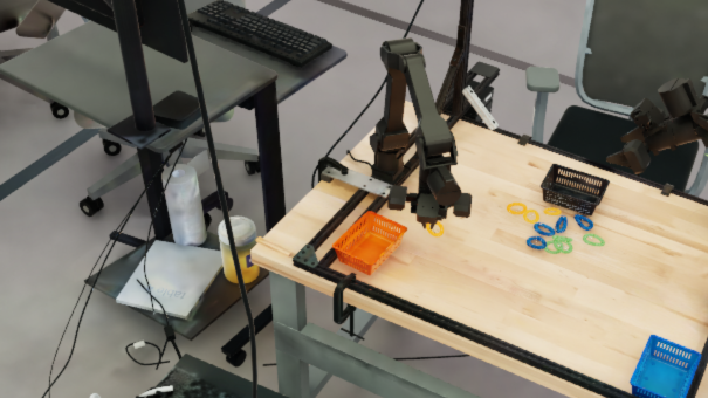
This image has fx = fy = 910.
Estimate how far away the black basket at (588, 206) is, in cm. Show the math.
Actual span ~ 16.4 cm
Edge pixels: (543, 180), (602, 198)
Apparent span = sqrt((602 - 543)**2 + (198 - 180)**2) = 62 px
Depth = focal length * actual span / apparent span = 910 * 16.4 / 62 = 240.7 cm
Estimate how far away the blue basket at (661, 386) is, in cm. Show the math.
Actual span ~ 11.4 cm
Edge pixels: (637, 361), (690, 383)
Apparent span = sqrt((690 - 637)**2 + (383 - 361)**2) = 57 px
Depth = focal length * actual span / apparent span = 910 * 11.4 / 57 = 182.0 cm
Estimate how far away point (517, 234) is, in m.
2.241
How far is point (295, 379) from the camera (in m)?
2.459
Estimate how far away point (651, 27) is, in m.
3.052
